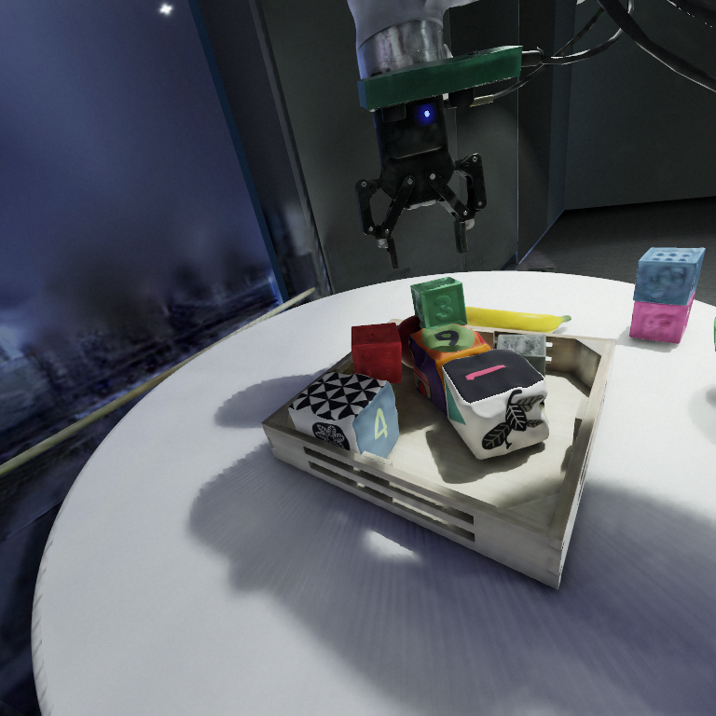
Relative to the camera, the green cube at (443, 309) sits at a depth of 44.5 centimetres.
The picture puts the red cube at (377, 340) at a depth of 40.3 centimetres.
The real-world distance between the pink cube at (654, 315) and the green cube at (443, 309) is approximately 27.7 centimetres.
Along the camera's viewing axis, the spot at pixel (298, 583) is 29.1 centimetres out.
The offset in depth of the pink cube at (654, 315) relative to the patterned cube at (368, 408) is 11.9 centimetres.
